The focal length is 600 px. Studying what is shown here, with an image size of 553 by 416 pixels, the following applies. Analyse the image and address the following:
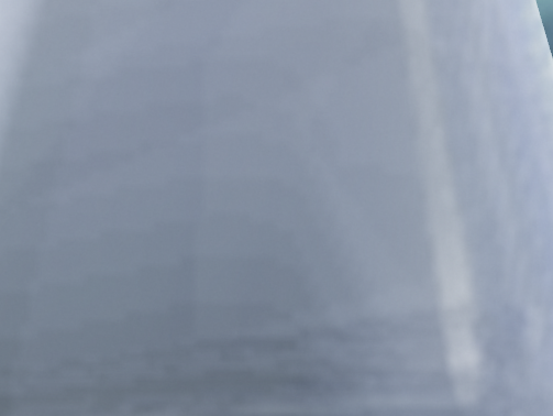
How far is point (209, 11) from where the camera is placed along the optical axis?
67 mm

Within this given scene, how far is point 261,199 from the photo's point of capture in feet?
0.169

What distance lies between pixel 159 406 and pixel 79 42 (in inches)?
1.93

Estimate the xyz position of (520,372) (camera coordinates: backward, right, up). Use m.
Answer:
(-0.038, 0.016, -0.011)

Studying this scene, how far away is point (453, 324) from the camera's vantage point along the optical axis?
40 millimetres

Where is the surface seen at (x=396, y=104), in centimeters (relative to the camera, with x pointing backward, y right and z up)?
(-4.9, 1.0, 0.9)

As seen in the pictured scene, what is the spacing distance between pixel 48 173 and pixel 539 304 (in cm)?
5.2

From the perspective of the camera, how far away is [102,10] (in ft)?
0.254

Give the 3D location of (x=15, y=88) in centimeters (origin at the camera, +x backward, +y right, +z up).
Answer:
(-7.9, -3.4, 1.6)

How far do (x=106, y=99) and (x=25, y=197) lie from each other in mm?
14

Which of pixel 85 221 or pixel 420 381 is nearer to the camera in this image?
pixel 420 381

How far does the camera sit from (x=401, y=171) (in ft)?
0.151

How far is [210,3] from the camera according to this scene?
6.7 centimetres

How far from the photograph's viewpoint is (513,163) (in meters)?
0.045

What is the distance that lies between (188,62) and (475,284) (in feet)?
0.129

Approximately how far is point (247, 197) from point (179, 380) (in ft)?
0.053

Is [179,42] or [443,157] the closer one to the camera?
[443,157]

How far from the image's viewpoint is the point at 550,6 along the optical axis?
27.1 centimetres

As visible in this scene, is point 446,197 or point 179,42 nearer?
point 446,197

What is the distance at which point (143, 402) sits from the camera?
49 millimetres

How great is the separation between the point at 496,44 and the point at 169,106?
0.032 meters
